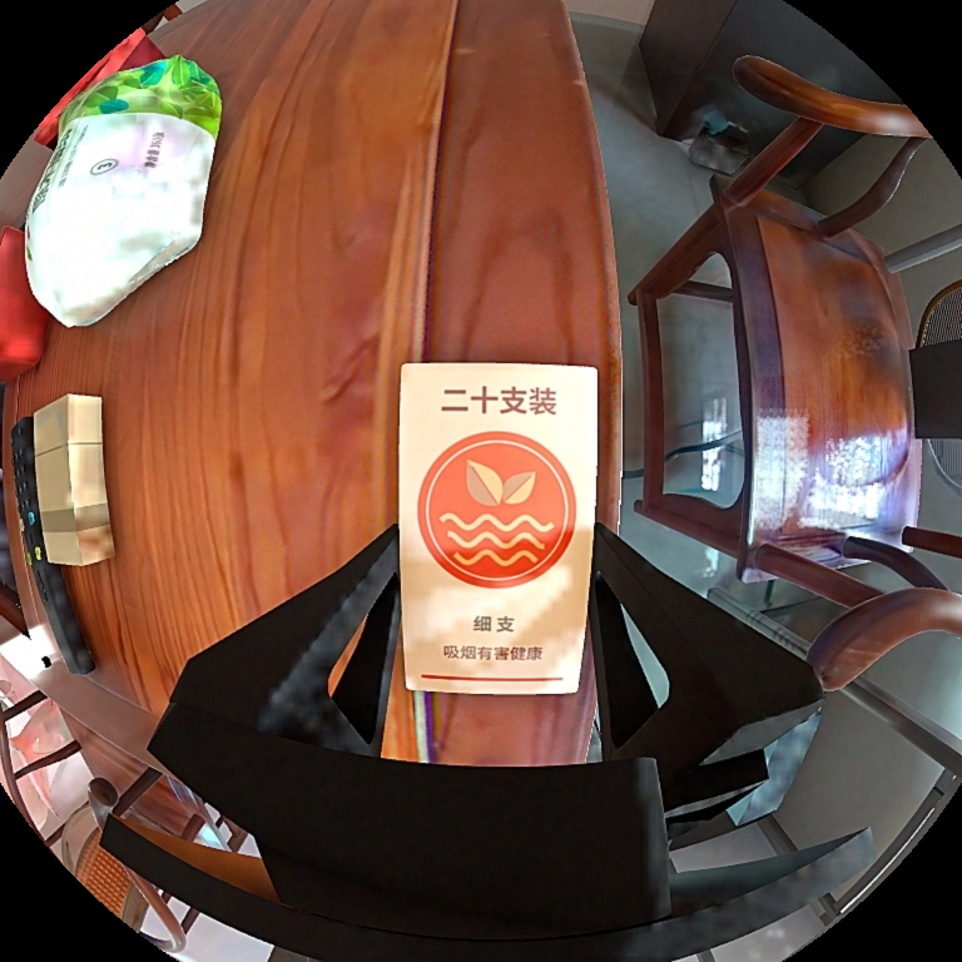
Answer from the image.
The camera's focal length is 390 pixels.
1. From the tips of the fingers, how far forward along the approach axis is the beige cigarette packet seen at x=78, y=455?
16 mm from the fingertips.
